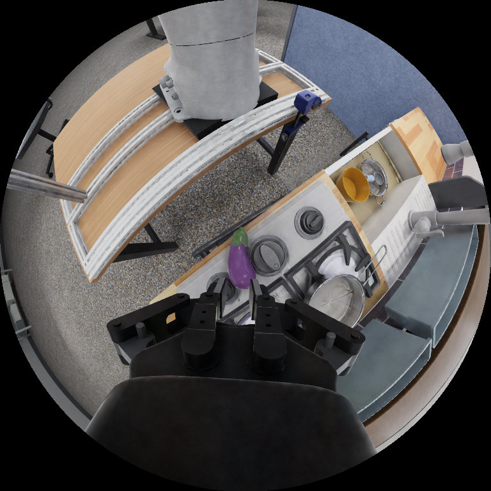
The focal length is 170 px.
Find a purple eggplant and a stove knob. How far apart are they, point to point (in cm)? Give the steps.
Purple eggplant: pixel (238, 278), depth ≈ 20.2 cm
Stove knob: pixel (273, 257), depth ≈ 21.4 cm
Difference in the image plane ≈ 5.1 cm
Depth difference = 21.4 − 20.2 = 1.2 cm
Total distance = √(difference in the image plane² + depth difference²) = √(5.1² + 1.2²) = 5.2 cm
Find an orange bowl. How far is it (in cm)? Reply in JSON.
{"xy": [350, 179], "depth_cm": 33.5}
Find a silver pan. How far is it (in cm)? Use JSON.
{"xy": [337, 296], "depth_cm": 22.1}
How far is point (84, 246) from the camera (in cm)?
23.6
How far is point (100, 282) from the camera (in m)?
0.768
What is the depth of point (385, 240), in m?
0.252
